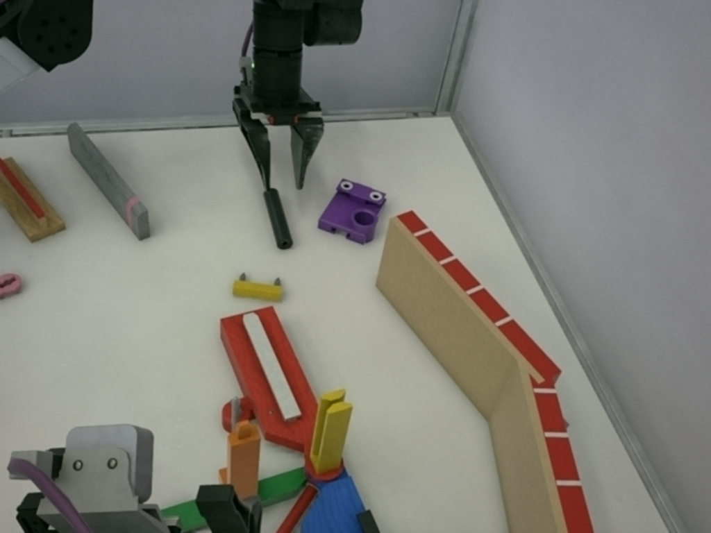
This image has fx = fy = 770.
farthest of the black cylinder located at <277, 207> and the spot at <616, 486>	The black cylinder located at <277, 207>
the staple located at <271, 295> camera range	863 mm
the spot at <63, 162> range from camera	983 mm
the grey plank located at <80, 140> camera depth	952 mm
the long light bar located at <260, 332> distance to camera	788 mm
the staple located at <271, 295> → the black cylinder located at <277, 207> length	134 mm
